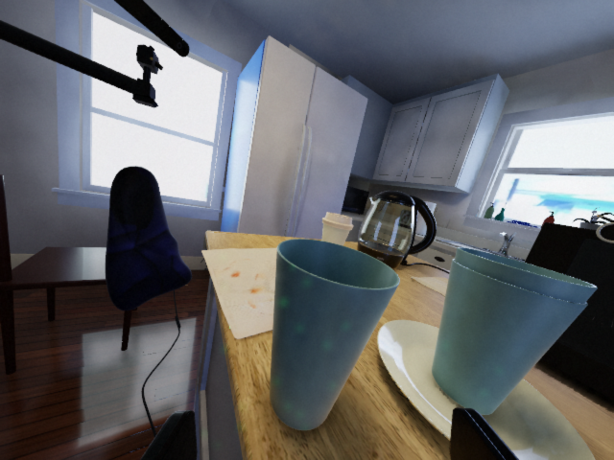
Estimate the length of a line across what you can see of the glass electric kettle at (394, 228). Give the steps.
Physical span ≈ 21.1 cm
Endpoints: (363, 218), (431, 242)
Span in the image = √((431 − 363)² + (242 − 218)²) = 72 px
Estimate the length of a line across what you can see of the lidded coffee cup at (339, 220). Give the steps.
Physical span ≈ 8.4 cm
Endpoints: (323, 217), (353, 224)
Span in the image = √((353 − 323)² + (224 − 217)²) = 31 px
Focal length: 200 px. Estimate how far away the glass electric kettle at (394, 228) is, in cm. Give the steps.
Depth = focal length × physical span / span in the image = 200 × 21.1 / 72 = 58.6 cm
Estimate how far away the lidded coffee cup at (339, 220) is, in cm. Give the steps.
Depth = focal length × physical span / span in the image = 200 × 8.4 / 31 = 54.2 cm
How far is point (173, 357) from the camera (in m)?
1.114
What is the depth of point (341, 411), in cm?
16.3
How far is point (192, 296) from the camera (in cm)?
166.7
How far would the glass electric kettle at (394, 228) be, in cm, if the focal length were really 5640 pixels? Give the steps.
Depth = focal length × physical span / span in the image = 5640 × 21.1 / 72 = 1652.8 cm
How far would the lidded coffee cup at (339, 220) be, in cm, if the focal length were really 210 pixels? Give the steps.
Depth = focal length × physical span / span in the image = 210 × 8.4 / 31 = 56.9 cm
